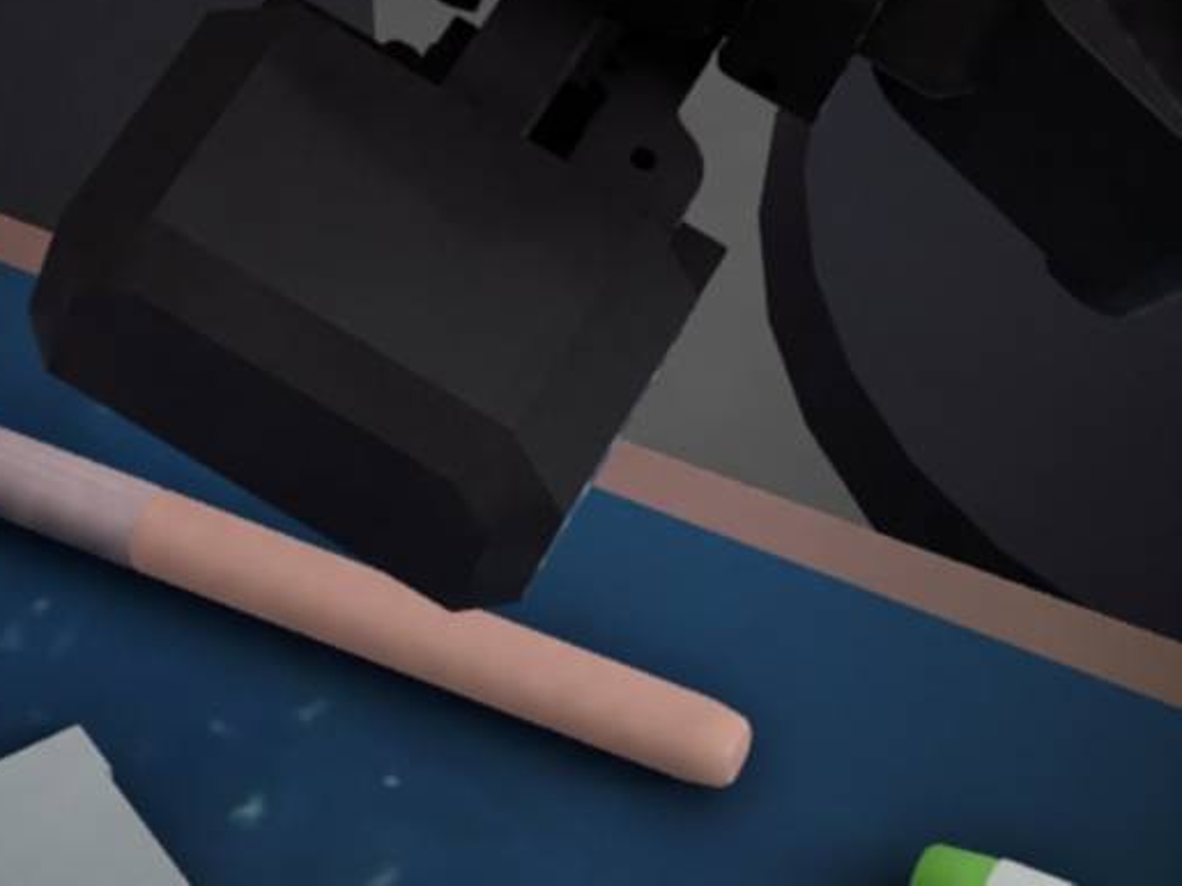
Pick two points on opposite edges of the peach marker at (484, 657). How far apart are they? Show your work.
Physical size ≈ 9.4 cm
Endpoints: (135, 523), (744, 757)
Size in pixels = √((744 - 135)² + (757 - 523)²) = 652 px
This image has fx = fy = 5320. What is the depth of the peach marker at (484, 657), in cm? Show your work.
Depth = focal length · physical size / size in pixels = 5320 · 9.4 / 652 = 76.7 cm
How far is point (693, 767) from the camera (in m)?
0.726
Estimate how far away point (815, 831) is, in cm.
72.7
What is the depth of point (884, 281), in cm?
116.7
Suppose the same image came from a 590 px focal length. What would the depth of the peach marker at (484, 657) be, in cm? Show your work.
Depth = focal length · physical size / size in pixels = 590 · 9.4 / 652 = 8.5 cm
